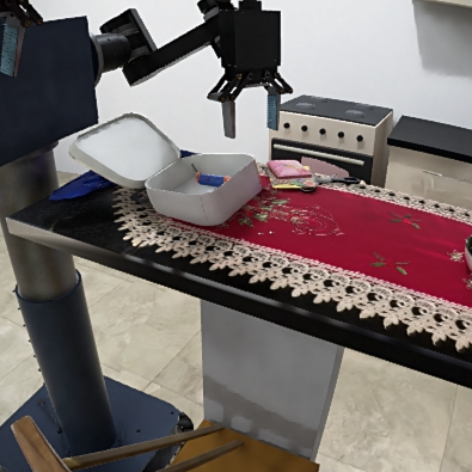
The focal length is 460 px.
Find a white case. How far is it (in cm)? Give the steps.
Pixel: (147, 151)
Opposite edges: (76, 136), (249, 200)
Size in the image = sqrt((249 - 76)^2 + (200 - 136)^2) = 184 px
Real size: about 29.5 cm
Depth = focal length * real size / size in the image = 460 * 29.5 / 184 = 73.8 cm
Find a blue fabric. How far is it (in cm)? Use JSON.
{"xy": [91, 178], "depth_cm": 81.7}
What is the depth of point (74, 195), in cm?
76.5
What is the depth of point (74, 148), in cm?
67.7
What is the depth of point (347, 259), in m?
0.551
